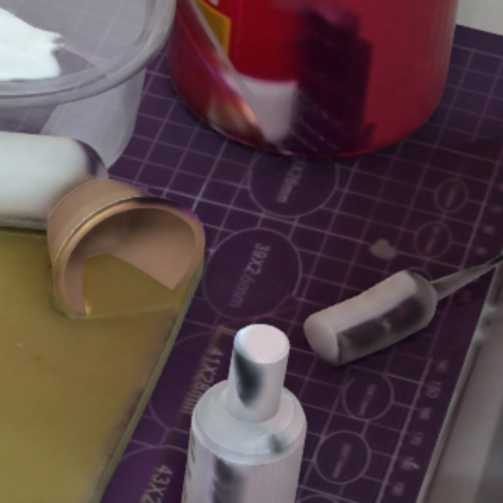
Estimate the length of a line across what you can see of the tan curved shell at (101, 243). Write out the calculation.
Real size ≈ 4.4 cm
Edges: (50, 259), (196, 216)
Apparent size = √((196 − 50)² + (259 − 216)²) = 152 px
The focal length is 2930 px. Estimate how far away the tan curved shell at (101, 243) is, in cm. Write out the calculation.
Depth = focal length × real size ÷ apparent size = 2930 × 4.4 ÷ 152 = 84.8 cm
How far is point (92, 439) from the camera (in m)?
0.786
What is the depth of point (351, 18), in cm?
85.0
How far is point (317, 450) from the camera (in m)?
0.803
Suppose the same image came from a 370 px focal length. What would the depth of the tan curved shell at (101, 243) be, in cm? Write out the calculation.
Depth = focal length × real size ÷ apparent size = 370 × 4.4 ÷ 152 = 10.7 cm
